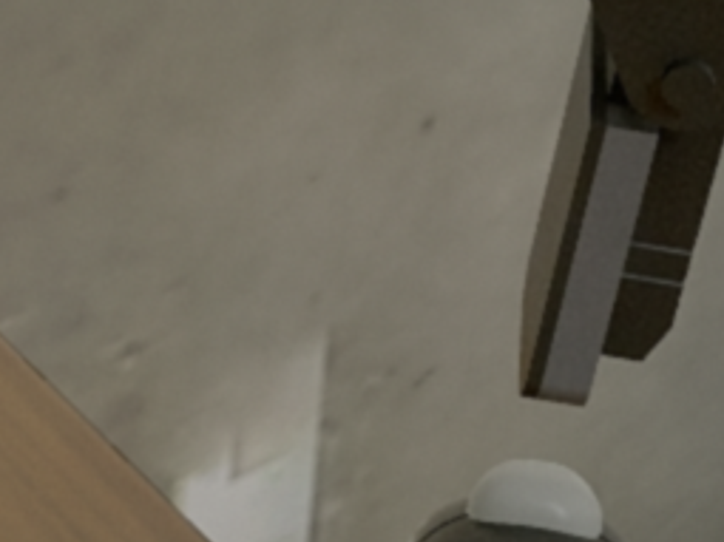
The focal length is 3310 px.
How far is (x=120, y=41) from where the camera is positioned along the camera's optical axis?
32.30 inches

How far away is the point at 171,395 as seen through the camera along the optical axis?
2.991 ft

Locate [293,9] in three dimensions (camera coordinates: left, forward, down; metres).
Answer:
(0.018, 0.857, -0.068)

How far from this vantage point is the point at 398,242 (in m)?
0.941

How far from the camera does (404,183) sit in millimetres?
928

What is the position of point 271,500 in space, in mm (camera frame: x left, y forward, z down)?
(27, 969, 67)

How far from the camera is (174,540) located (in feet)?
2.300

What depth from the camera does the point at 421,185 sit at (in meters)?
0.934

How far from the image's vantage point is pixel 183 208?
87.1 cm

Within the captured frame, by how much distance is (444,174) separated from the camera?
93.8cm

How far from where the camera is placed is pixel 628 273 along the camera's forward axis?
0.334 metres

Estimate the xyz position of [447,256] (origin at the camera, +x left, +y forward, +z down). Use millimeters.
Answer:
(-25, 960, -4)
